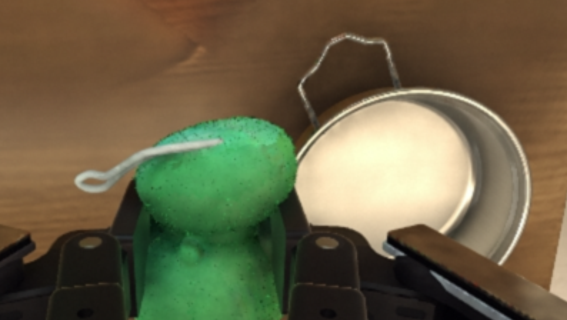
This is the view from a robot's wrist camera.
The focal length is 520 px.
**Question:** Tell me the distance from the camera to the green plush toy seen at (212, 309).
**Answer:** 127 mm

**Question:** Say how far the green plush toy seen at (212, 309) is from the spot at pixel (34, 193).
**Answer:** 136 mm

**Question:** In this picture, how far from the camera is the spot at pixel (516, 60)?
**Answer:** 229 mm

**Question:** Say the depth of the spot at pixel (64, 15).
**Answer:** 199 mm

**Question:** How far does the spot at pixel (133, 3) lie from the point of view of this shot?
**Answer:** 201 mm

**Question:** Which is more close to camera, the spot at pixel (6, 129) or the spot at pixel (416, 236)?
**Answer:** the spot at pixel (416, 236)

